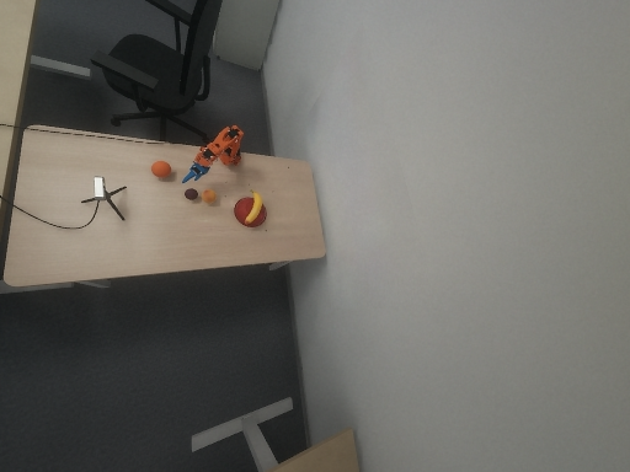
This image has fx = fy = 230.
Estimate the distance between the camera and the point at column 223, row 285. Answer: 1.69 m
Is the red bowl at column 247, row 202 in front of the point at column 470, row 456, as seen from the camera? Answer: no
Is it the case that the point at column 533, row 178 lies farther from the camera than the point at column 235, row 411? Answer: no
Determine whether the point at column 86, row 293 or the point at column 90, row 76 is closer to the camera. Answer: the point at column 86, row 293
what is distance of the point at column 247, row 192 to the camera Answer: 1.19 m
